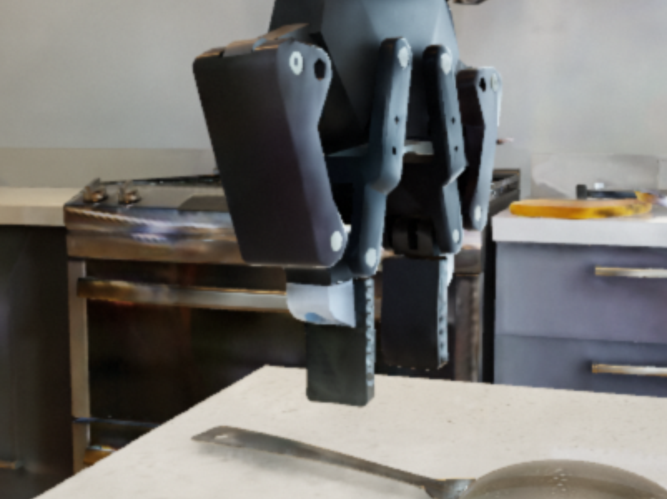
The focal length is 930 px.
Could you estimate how far the drawer at <617, 278> is from the camera in metres? Round it. Leave out the unit.
=> 1.5
Say the depth of point <4, 343>. (in metres) Round it. Leave out the unit.
=> 1.8
Taking depth into account, what's the distance between point <17, 316> and the drawer at <617, 278> in metres? Round it. Leave out the unit.
=> 1.1
what is distance of point <647, 320> to the camera
(in metres) Round it. Leave out the unit.
=> 1.5
From this vantage point, how far off is point <17, 316> in metres? Round it. Leave out the unit.
=> 1.8
what is distance of point <263, 303> to the camera
(in metres) Round it. Leave out the unit.
=> 1.5
dist point <647, 112> to point <4, 343> in metres? Round it. Leave out the unit.
=> 1.4
Less than 0.96m from the camera: is that where point <647, 112> is? Return a boolean.
=> false
